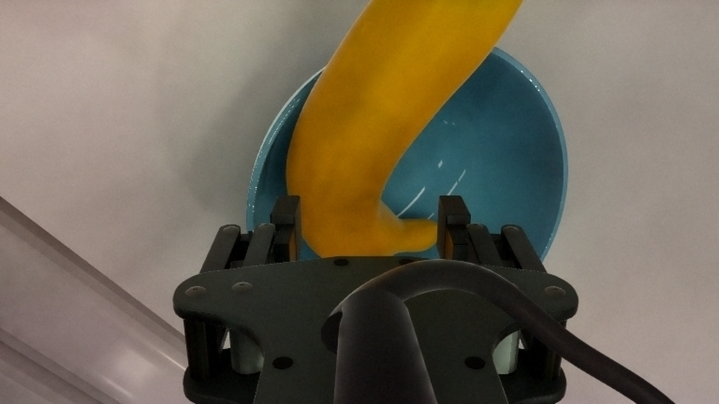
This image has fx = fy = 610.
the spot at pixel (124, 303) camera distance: 79.0 centimetres
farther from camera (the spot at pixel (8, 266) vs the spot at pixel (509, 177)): the spot at pixel (8, 266)
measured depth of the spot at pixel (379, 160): 21.6 centimetres
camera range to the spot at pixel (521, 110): 28.3 centimetres
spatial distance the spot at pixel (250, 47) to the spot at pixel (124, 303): 59.4 centimetres
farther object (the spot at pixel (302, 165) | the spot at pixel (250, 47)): the spot at pixel (250, 47)
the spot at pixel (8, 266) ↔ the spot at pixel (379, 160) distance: 65.8 centimetres
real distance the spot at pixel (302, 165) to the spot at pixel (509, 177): 12.7 centimetres
